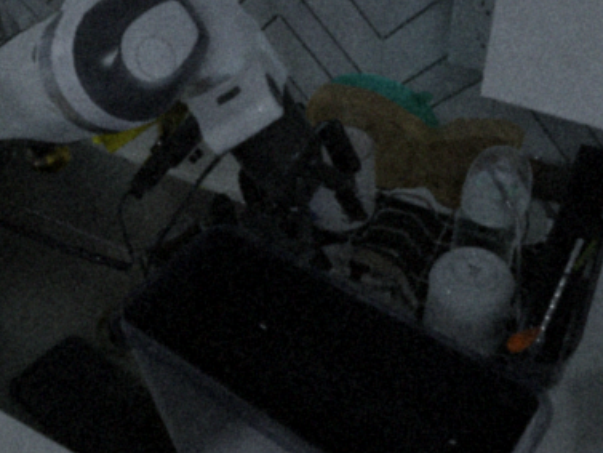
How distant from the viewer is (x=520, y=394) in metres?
0.47

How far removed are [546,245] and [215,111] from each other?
0.34 m

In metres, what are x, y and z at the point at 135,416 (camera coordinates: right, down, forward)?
(-0.233, 0.267, 1.002)

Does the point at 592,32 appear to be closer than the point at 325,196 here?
Yes

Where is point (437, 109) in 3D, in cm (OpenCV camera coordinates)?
(17.4, -14.9, 92.0)

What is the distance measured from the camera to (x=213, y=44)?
56.1 centimetres

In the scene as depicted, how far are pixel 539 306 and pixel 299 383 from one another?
0.888ft

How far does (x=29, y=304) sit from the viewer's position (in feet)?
3.87

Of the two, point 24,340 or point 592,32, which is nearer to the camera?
point 592,32

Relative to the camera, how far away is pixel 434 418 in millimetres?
535

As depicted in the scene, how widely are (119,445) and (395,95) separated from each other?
59.3 centimetres

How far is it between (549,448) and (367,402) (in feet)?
0.86

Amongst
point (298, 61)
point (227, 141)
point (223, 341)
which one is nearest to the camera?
point (227, 141)

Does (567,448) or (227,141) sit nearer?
(227,141)

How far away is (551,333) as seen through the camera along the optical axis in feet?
2.33

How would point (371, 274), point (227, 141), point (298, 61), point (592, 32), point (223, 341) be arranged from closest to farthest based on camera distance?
point (592, 32), point (227, 141), point (223, 341), point (371, 274), point (298, 61)

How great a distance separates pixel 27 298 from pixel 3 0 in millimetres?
507

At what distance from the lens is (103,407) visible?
1.01m

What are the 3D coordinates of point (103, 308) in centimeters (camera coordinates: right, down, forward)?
(-32.4, 13.4, 117.3)

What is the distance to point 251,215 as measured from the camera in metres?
0.63

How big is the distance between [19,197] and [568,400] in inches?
39.64

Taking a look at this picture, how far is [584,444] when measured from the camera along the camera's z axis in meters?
0.70

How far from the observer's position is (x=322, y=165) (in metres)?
0.67
